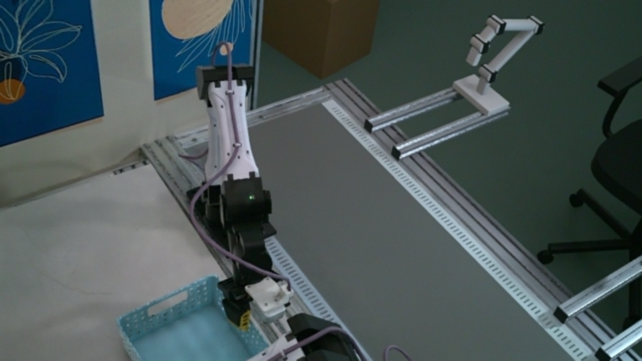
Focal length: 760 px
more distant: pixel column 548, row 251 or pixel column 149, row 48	pixel column 548, row 251
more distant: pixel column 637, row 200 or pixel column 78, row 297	pixel column 637, row 200
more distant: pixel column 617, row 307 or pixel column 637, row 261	pixel column 617, row 307
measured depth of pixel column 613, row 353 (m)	1.5
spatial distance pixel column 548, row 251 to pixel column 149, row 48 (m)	1.7
